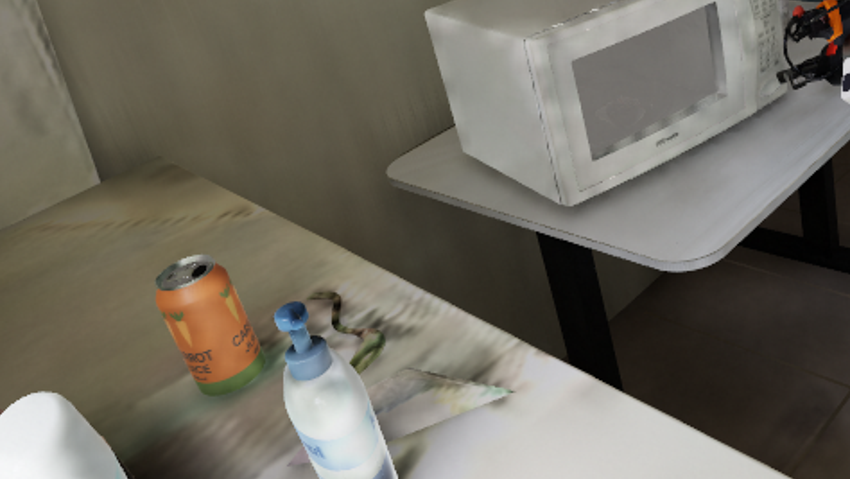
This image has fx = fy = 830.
The 3D distance between the orange soda can @ (208, 341) and the white microwave @ (651, 52) comes to 0.832 metres.
The physical length of the orange soda can @ (208, 341) comes to roughly 0.135 metres.
Measured from the camera, the orange soda can @ (208, 341) is 0.767 metres away.
In this photo, of the white microwave @ (651, 52) and the soap bottle @ (318, 388), the more distant one is the white microwave.
